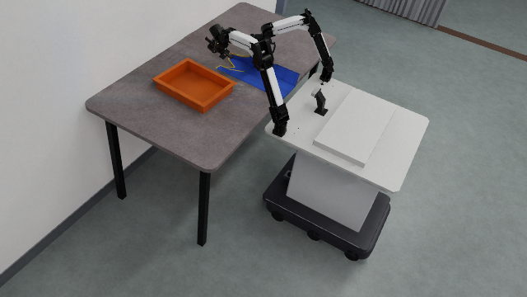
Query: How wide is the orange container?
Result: Just about 35 cm.
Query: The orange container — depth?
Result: Around 233 cm.
